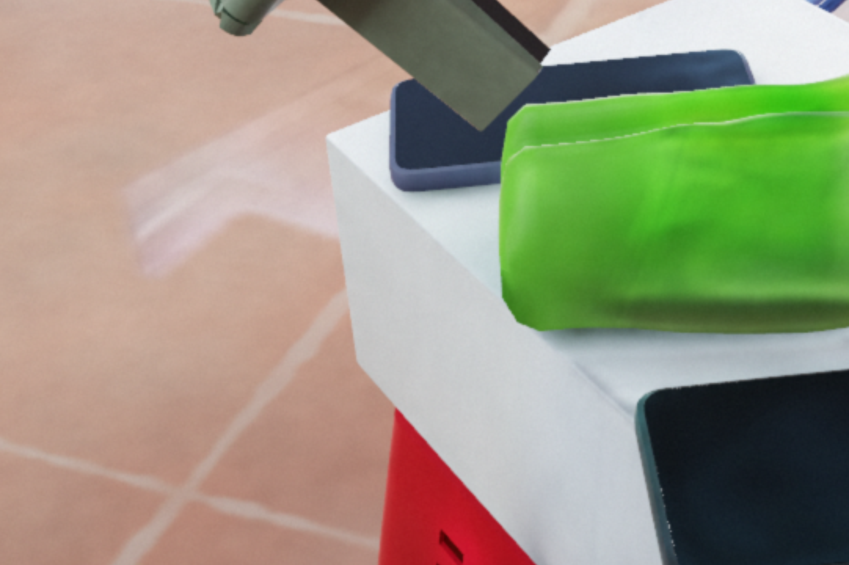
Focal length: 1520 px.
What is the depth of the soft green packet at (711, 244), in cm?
51.1
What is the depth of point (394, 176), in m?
0.579
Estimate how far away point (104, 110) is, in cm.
133.2
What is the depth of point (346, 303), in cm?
107.4
